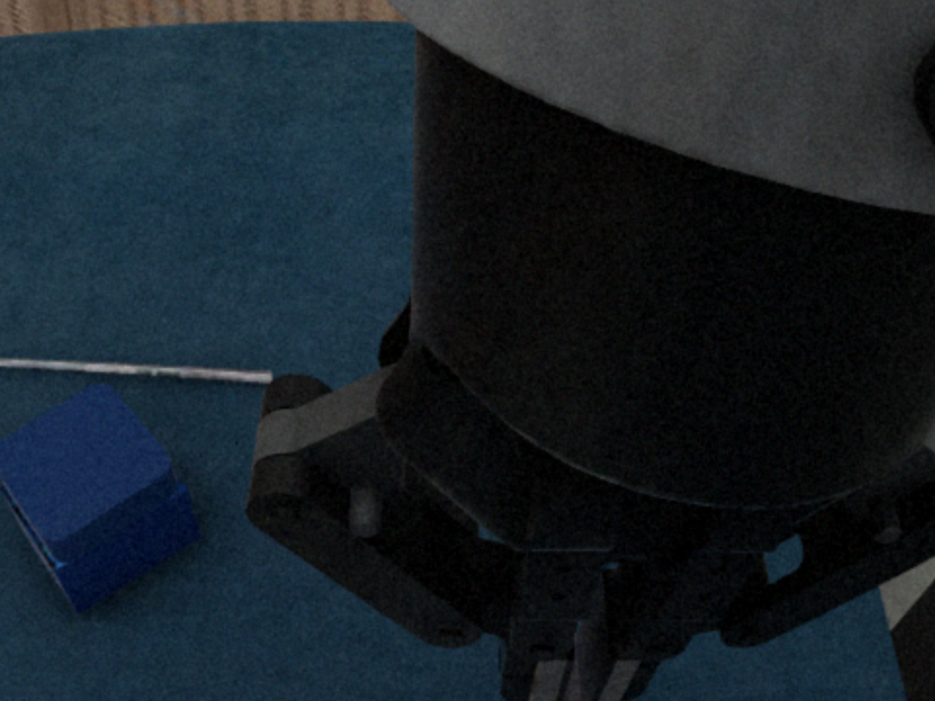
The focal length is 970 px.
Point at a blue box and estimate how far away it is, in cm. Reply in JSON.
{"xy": [94, 503], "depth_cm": 35.5}
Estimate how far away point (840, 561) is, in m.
0.164
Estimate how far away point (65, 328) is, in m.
0.480
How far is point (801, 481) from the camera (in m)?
0.098
